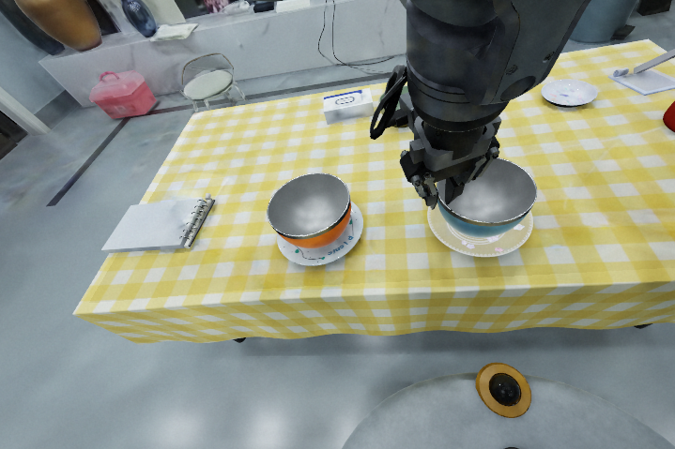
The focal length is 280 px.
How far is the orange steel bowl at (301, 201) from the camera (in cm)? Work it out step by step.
Real size ≈ 12.4 cm
Edge pixels: (266, 210), (350, 210)
Size in the image = 350 - 266 = 84 px
Depth = focal length · real size / size in the image = 280 · 12.4 / 84 = 41.3 cm
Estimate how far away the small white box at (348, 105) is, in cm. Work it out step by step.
Real size ≈ 10.7 cm
Edge pixels: (324, 111), (372, 101)
Size in the image = √((372 - 324)² + (111 - 101)²) = 49 px
Depth = focal length · real size / size in the image = 280 · 10.7 / 49 = 61.1 cm
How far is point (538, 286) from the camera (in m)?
0.352
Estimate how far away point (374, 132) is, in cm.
20.6
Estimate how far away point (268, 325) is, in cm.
47.9
